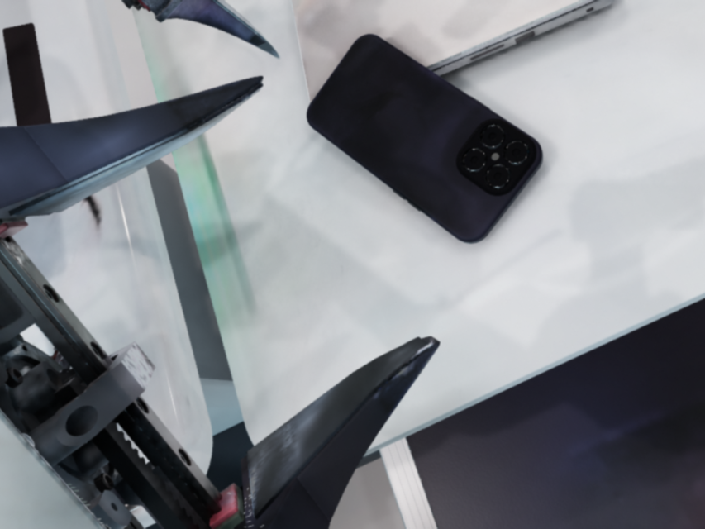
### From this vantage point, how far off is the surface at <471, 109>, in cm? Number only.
41.8

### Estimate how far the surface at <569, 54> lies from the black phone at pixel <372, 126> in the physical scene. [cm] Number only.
14.3

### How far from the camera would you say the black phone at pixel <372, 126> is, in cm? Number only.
44.4

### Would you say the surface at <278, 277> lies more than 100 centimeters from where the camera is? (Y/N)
N

